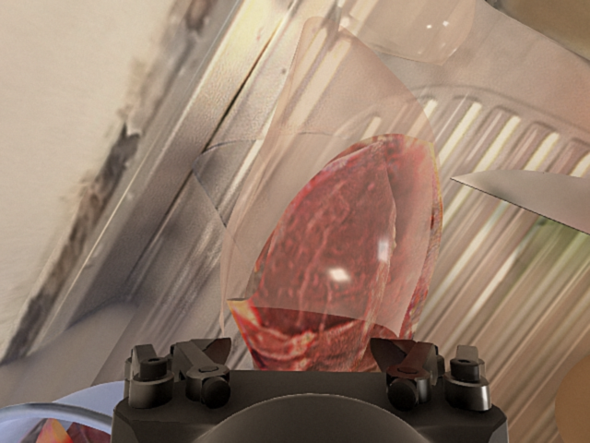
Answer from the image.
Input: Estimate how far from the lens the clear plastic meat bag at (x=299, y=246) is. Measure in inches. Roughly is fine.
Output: Depth: 6 in.
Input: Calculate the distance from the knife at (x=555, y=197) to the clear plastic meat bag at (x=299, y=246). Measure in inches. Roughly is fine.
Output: Looks like 6 in.
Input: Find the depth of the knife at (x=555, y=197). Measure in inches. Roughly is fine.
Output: That's 7 in.
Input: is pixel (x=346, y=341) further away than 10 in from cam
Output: Nope
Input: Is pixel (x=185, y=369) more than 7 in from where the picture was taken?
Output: Nope
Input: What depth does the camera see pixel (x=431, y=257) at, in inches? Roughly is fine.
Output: Maybe 8 in.
